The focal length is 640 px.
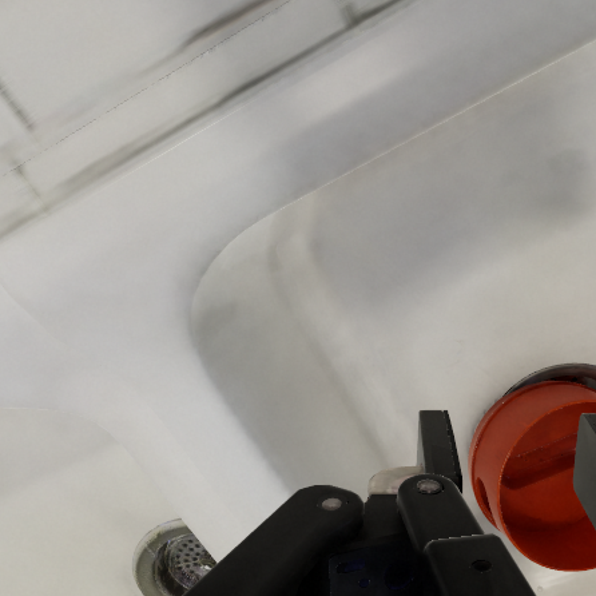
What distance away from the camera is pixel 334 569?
0.353 ft

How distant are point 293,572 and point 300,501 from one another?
1.9cm

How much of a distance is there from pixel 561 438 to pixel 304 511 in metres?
0.408

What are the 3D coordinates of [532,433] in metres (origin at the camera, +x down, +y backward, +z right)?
(0.099, -0.444, 0.170)

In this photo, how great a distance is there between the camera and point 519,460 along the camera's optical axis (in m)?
0.461

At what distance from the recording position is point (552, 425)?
0.444 m

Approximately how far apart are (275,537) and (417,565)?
28 mm

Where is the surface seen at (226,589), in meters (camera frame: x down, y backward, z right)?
(0.043, -0.091, -0.010)

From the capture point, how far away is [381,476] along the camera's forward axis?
0.429ft

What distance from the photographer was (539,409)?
395 mm

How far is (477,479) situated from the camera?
42.9 centimetres

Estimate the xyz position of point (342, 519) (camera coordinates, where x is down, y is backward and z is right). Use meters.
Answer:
(0.039, -0.108, 0.008)

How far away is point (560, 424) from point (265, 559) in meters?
0.402

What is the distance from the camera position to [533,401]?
410 mm

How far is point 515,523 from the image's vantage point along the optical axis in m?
0.452

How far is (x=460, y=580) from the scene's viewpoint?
0.270ft
